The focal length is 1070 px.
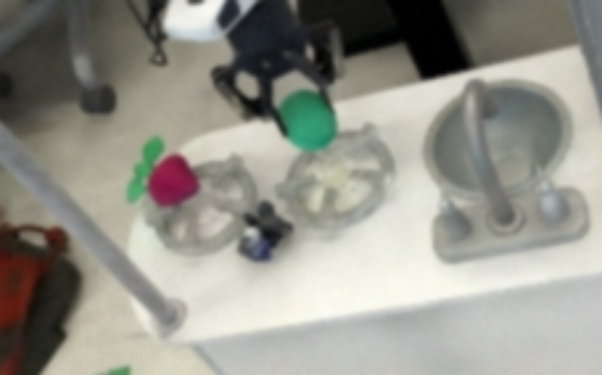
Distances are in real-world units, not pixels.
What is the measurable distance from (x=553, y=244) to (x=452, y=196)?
0.131 m

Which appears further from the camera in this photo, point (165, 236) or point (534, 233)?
point (165, 236)

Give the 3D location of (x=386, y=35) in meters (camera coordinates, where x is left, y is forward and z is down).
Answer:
(-0.156, 1.936, -0.275)

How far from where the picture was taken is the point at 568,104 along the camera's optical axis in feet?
3.825

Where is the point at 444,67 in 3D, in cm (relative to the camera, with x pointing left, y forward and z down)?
(-21.6, 160.1, -18.0)

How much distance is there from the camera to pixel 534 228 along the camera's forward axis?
1071mm

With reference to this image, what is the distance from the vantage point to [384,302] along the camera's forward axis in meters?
1.108

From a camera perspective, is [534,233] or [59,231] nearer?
[534,233]

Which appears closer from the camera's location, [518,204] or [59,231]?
[518,204]

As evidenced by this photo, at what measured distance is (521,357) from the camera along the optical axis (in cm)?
118.7

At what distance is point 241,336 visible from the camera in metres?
1.162

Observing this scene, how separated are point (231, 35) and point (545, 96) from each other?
1.201 feet

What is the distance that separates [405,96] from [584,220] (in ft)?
0.977

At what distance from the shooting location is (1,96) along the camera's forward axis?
2309 mm

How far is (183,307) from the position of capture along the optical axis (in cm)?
120.2

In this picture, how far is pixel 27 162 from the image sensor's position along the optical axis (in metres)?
0.982

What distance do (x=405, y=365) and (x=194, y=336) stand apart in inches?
9.46
